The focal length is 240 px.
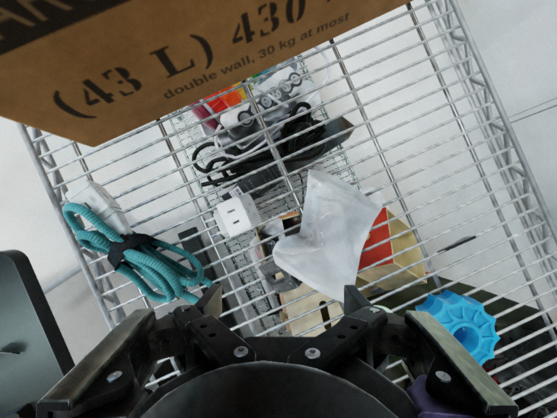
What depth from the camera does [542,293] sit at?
28.6 cm

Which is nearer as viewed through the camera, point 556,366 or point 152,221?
point 556,366

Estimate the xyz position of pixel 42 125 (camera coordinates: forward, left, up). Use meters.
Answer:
(0.230, 0.211, 0.075)

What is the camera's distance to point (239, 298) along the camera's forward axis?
0.976ft

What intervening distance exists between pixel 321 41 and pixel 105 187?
41.13 inches

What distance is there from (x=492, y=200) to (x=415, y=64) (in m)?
0.19

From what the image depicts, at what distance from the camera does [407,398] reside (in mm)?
75

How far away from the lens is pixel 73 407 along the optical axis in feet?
0.24

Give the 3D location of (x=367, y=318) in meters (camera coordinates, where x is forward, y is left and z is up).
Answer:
(0.115, -0.043, -0.052)

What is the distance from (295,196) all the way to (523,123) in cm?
106.8

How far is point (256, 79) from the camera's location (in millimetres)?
293

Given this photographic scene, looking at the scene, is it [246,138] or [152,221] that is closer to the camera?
[246,138]

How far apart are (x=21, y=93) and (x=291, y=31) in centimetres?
22.9

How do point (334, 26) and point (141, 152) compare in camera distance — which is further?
point (141, 152)

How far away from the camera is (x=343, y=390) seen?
0.155 feet

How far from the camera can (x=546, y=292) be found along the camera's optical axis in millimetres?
285

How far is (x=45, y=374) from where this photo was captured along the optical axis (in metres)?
0.26

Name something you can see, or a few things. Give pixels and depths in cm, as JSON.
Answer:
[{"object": "white plastic bag", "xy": [324, 256], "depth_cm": 24.3}, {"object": "white power adapter", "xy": [243, 208], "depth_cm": 25.7}, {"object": "teal coiled cord", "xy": [113, 219], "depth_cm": 25.5}]
